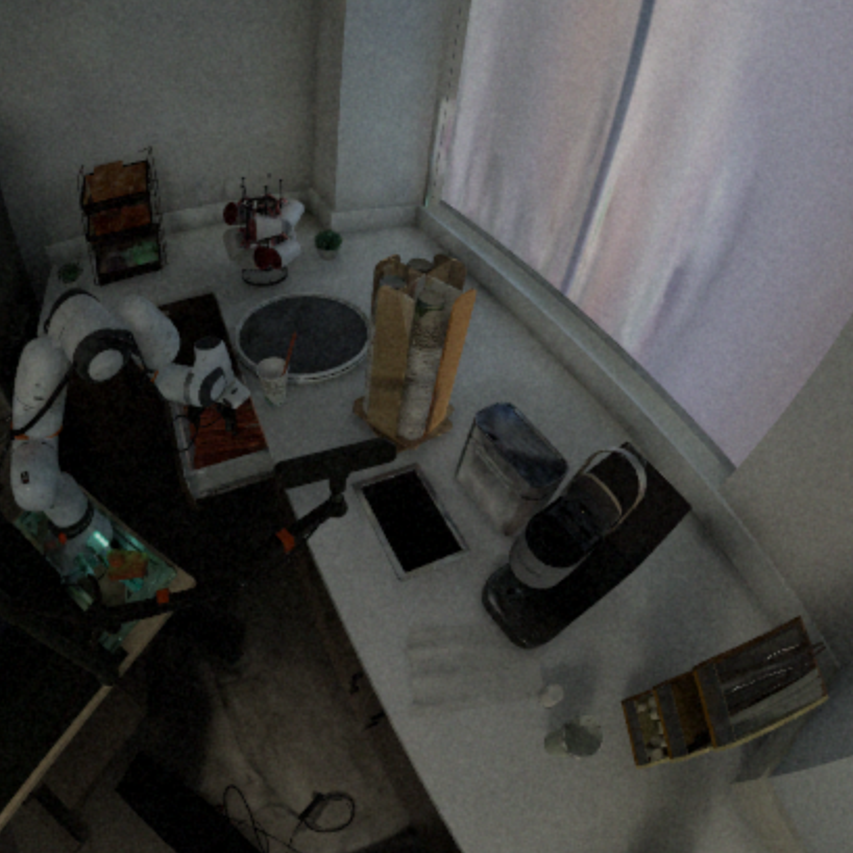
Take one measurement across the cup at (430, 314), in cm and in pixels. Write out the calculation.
Actual size ≈ 13.6 cm
Edge pixels: (425, 352), (434, 290)
Apparent size = √((434 - 425)² + (352 - 290)²) = 63 px
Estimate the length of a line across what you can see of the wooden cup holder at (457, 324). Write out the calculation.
Actual size ≈ 20.4 cm
Edge pixels: (373, 346), (458, 359)
Apparent size = √((458 - 373)² + (359 - 346)²) = 86 px
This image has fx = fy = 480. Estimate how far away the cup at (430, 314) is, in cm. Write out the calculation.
Distance = focal length × actual size / apparent size = 480 × 13.6 / 63 = 103.6 cm
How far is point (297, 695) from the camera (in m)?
1.554
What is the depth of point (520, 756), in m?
0.767
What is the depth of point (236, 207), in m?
1.579
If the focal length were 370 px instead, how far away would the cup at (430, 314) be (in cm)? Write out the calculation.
Distance = focal length × actual size / apparent size = 370 × 13.6 / 63 = 79.9 cm
